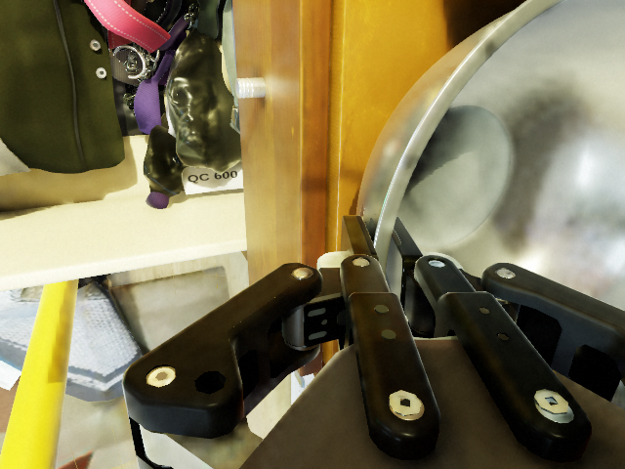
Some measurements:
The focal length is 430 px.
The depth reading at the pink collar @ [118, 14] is 35.8 centimetres.
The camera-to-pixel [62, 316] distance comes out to 78.3 centimetres.
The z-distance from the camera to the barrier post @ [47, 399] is 60.0 centimetres.
